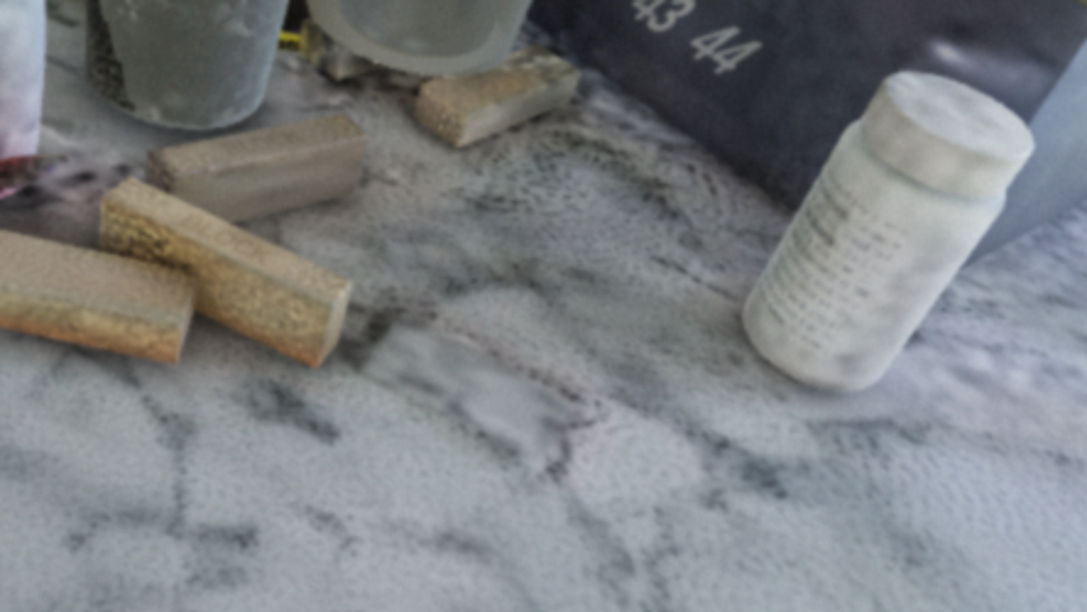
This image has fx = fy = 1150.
Compared to 3 inches, is the white pill bottle @ <848, 324> wider? Answer yes or no.

No.

